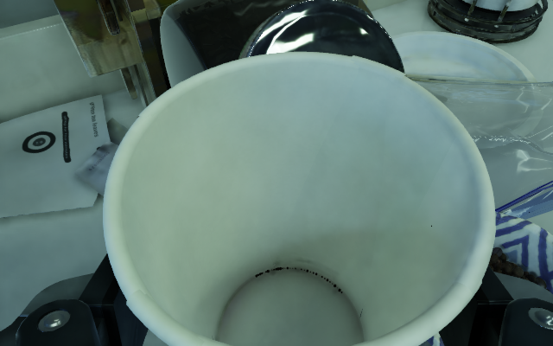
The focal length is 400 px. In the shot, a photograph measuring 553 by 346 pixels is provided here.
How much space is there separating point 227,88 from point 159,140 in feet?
0.079

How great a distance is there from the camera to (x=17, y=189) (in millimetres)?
410

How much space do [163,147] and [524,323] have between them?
8.5 centimetres

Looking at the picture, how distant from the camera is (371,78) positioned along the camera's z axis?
0.107 meters

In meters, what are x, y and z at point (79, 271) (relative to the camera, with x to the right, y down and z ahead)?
(-0.177, 0.088, 0.362)

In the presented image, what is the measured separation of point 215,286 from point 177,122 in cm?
8.0

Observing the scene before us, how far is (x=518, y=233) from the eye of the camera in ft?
1.149

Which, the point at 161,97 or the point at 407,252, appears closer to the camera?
the point at 161,97

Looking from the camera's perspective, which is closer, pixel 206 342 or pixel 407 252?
pixel 206 342

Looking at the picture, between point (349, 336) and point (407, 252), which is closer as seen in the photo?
point (407, 252)

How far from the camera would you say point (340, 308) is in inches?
6.88

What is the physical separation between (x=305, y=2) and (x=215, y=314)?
0.198 m

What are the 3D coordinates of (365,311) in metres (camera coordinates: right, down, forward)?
(0.036, 0.056, 0.162)

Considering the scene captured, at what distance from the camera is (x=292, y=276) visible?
184 millimetres

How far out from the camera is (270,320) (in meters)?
0.172

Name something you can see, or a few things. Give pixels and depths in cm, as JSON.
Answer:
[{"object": "paper cup", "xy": [303, 203], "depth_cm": 15.3}]

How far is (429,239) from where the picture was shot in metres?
0.103

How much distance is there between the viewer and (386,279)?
13.7 centimetres
